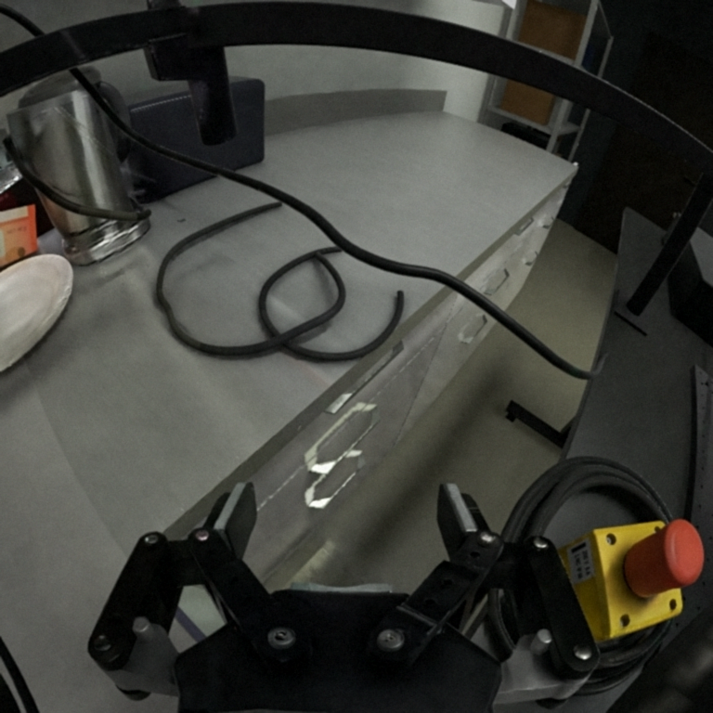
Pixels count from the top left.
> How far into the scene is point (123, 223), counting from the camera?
436 mm
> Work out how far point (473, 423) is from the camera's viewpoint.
1414 mm
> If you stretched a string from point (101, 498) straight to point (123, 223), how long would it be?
389 mm
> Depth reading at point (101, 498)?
236 mm
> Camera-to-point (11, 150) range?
280 mm
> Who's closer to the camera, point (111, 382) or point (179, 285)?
Point (111, 382)
